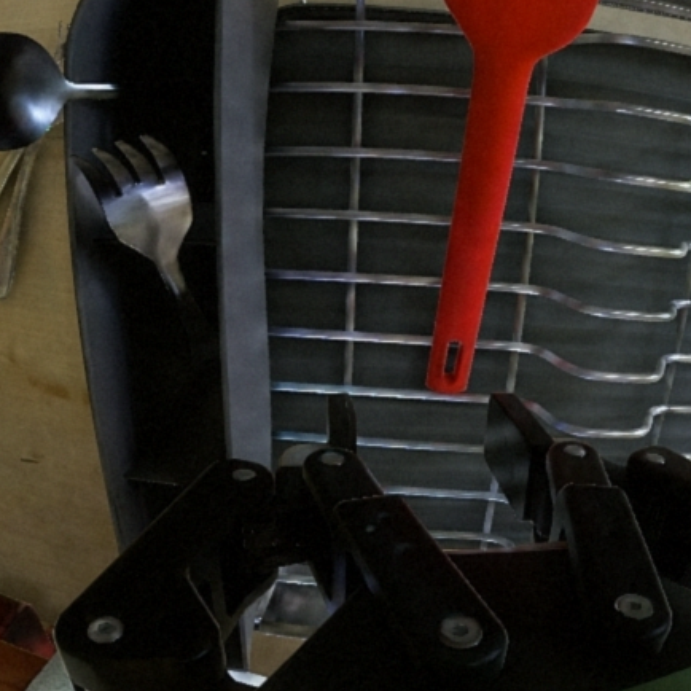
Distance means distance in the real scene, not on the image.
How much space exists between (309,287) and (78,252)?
0.143 meters

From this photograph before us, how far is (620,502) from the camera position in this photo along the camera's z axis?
0.316 feet

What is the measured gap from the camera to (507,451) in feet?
0.494

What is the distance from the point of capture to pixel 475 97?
20.2 centimetres

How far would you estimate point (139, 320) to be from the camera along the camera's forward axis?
0.227m

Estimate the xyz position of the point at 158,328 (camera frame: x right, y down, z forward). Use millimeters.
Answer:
(-79, -7, 244)

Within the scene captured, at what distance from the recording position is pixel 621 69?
26.1cm

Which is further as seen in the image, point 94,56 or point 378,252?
point 378,252

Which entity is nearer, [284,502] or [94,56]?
[284,502]

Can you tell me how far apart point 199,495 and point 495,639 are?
0.199 ft

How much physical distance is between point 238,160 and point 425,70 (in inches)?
4.90

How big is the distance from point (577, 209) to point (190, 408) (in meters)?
0.219

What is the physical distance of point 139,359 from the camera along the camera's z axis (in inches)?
9.06

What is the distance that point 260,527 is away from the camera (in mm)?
113

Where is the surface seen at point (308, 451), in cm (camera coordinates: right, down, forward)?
(-0.9, 2.5, 13.6)

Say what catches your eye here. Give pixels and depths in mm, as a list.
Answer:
- silver spoon (27, 91): 152 mm
- fork (161, 207): 175 mm

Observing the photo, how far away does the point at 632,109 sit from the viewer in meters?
0.214

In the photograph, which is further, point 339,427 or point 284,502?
point 339,427
